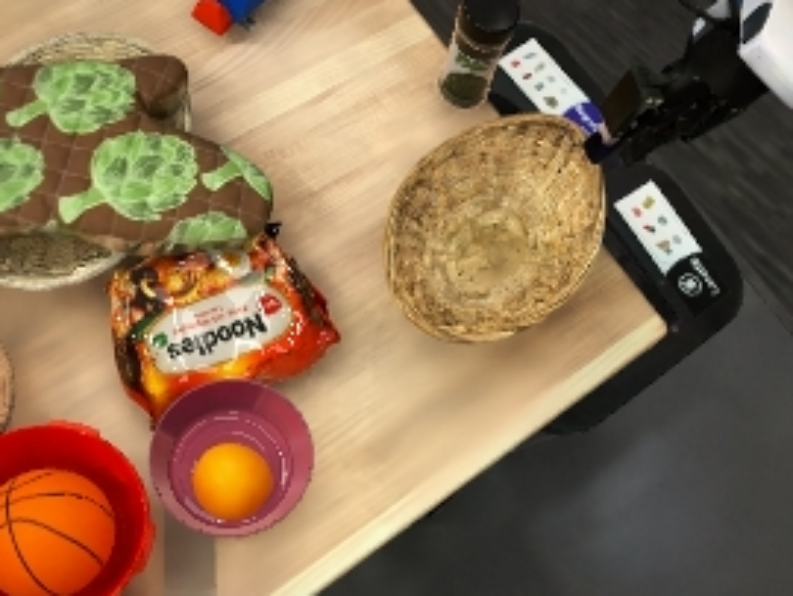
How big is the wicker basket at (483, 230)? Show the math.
Actual size ≈ 20.5 cm
Edge pixels: (384, 274), (604, 186)
Size in the image = √((604 - 384)² + (274 - 186)²) = 237 px
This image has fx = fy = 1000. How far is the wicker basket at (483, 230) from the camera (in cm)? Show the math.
Depth = focal length × actual size / size in the image = 1000 × 20.5 / 237 = 86.5 cm
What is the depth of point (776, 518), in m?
1.93
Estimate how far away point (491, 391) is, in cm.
84.2
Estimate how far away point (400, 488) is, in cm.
79.9
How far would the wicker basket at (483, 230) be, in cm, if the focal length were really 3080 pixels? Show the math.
Depth = focal length × actual size / size in the image = 3080 × 20.5 / 237 = 266.4 cm
